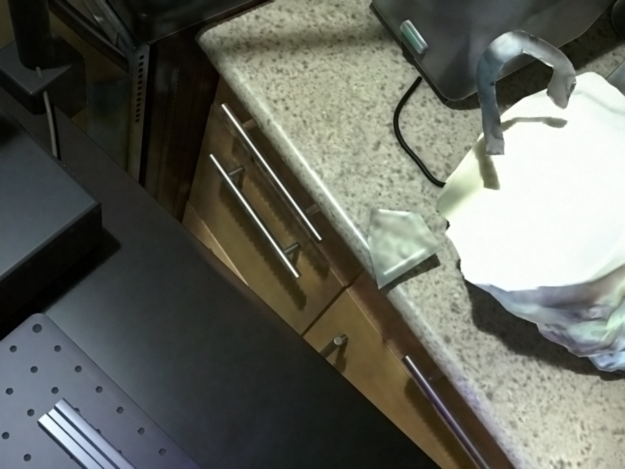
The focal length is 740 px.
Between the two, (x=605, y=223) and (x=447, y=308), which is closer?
(x=605, y=223)

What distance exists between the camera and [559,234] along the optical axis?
61.1cm

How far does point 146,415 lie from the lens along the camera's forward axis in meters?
0.633

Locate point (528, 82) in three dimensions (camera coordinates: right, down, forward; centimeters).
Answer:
(26.5, -18.6, 90.0)

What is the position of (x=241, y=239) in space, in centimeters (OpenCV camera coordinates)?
(-10.8, 0.8, 111.3)

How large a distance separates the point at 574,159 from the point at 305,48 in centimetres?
33.4

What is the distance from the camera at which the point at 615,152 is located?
0.663 m

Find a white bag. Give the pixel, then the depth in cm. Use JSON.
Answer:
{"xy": [539, 198], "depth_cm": 65.2}

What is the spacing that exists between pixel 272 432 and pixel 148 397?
0.378 feet

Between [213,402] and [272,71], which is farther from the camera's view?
[272,71]

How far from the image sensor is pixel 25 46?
67.4 cm

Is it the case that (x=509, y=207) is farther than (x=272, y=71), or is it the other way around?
(x=272, y=71)

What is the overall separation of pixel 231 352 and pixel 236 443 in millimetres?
83

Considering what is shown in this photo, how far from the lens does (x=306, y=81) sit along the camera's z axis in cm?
81.9

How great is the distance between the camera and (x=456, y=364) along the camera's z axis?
731 mm

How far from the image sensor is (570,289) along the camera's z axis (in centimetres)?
57.6

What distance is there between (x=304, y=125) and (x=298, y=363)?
26.0 centimetres

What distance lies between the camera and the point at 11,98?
727 millimetres
